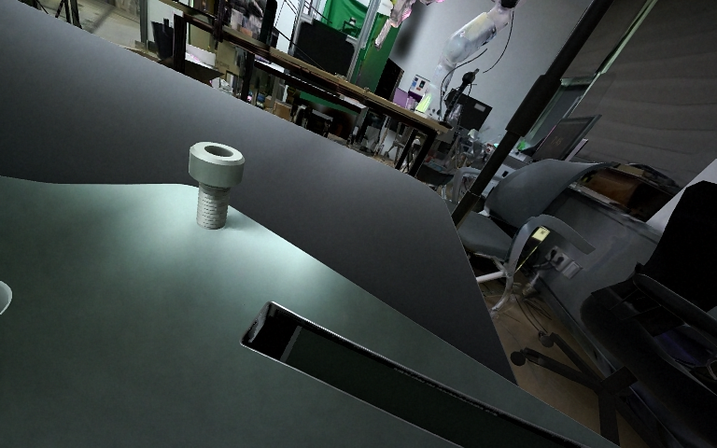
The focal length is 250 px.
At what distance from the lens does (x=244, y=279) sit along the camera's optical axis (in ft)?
0.207

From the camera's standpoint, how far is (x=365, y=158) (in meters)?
0.309

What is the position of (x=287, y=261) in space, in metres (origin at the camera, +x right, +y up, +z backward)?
(-0.022, -0.011, -0.074)

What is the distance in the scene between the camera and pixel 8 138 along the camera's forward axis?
0.339 feet

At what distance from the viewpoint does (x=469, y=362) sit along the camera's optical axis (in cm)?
6.8

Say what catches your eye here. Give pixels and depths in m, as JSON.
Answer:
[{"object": "bolt", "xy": [205, 161], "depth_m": 0.060}]

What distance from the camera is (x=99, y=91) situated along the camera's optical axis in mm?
177

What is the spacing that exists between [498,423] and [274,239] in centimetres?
7.7

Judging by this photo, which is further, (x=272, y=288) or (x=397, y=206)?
(x=397, y=206)

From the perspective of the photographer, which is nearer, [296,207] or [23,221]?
[23,221]

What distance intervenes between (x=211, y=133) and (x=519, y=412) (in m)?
0.231

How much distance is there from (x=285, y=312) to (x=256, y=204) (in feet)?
0.281

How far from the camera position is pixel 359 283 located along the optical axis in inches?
4.35

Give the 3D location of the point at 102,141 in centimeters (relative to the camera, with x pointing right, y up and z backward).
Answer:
(-13.2, 4.3, -12.7)

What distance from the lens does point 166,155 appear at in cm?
13.9

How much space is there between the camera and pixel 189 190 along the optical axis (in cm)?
8.5

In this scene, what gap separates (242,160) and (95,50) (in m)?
0.350

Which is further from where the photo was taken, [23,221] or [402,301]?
[402,301]
